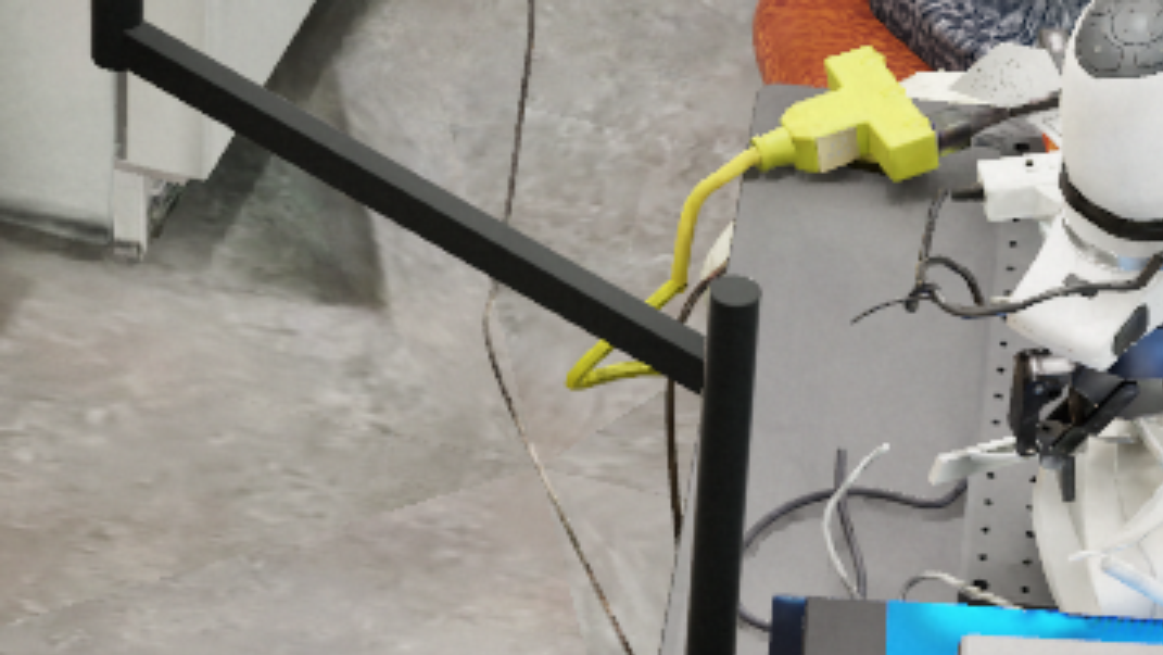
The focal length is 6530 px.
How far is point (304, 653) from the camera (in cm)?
479.7
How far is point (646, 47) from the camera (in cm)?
542.7
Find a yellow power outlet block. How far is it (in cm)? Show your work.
Position in the image: (822, 131)
Opposite edges: (759, 154), (911, 103)
Span in the image = √((911 − 759)² + (154 − 103)²) = 160 px
True span ≈ 9.9 cm
Depth = focal length × true span ÷ span in the image = 6530 × 9.9 ÷ 160 = 404.0 cm
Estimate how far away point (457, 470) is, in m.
4.98
